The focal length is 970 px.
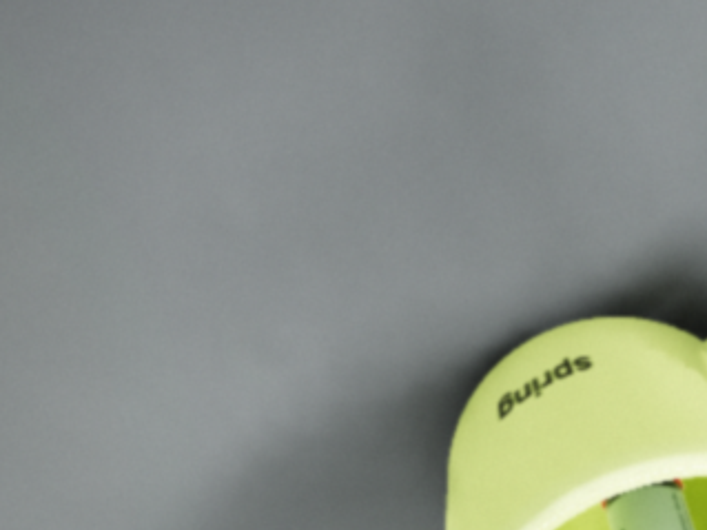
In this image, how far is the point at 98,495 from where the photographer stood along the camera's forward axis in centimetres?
26.2

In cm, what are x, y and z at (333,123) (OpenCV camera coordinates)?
(-0.5, -3.5, 23.8)

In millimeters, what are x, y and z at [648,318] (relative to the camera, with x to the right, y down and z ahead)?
(74, 14, 239)

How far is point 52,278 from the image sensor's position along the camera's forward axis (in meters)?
0.25

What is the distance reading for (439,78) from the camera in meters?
0.23

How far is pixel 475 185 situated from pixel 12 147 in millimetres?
113

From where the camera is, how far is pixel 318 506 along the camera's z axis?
257mm

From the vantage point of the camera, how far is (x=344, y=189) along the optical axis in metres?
0.24

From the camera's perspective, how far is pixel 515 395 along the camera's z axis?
8.17 inches

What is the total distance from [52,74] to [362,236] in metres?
0.08

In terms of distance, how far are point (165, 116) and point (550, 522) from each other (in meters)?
0.14

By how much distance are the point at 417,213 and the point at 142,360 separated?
0.258ft

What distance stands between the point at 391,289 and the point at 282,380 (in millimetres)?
36

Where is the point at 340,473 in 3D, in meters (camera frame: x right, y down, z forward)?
(-0.003, 0.054, 0.255)

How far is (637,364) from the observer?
19.4 cm

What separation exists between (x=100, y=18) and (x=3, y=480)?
0.12 meters

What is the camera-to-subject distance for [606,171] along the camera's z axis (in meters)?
0.23

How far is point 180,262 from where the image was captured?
24.8 centimetres
